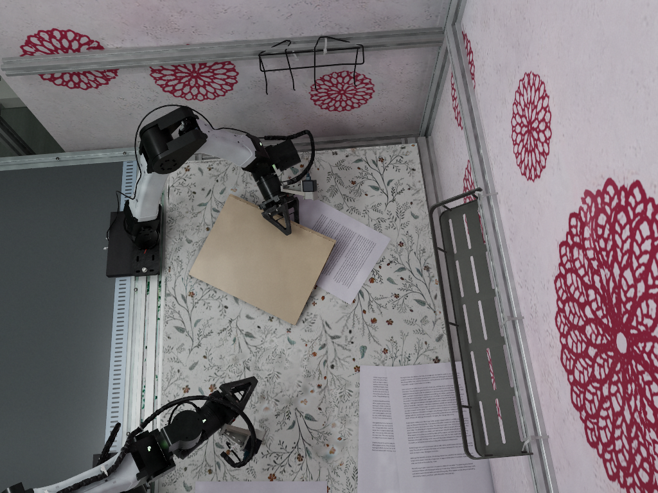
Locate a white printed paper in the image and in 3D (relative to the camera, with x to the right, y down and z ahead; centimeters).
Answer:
(382,473), at (12.0, 51.2, 130.3)

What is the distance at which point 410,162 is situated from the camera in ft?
5.277

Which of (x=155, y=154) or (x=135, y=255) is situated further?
(x=135, y=255)

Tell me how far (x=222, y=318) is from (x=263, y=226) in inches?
10.08

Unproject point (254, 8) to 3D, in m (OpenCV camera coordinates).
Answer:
(-0.156, -0.503, 1.219)

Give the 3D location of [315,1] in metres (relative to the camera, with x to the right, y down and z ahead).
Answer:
(-0.029, -0.515, 1.214)

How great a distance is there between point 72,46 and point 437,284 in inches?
40.26

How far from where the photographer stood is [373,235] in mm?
1524

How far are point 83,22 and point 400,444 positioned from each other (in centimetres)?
115.7

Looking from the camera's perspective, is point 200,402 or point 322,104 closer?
point 200,402

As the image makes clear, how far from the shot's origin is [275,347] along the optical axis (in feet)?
4.656

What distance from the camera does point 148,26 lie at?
1247mm

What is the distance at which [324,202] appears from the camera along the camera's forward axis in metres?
1.567

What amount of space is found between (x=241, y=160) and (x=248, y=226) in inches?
8.70

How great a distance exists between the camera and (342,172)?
5.251 ft

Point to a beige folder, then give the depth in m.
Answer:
(292, 265), 1.466 m

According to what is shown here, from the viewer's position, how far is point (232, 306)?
146.1 cm

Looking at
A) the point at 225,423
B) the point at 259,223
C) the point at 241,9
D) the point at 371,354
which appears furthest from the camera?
the point at 259,223

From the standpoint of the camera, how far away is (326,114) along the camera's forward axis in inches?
62.74
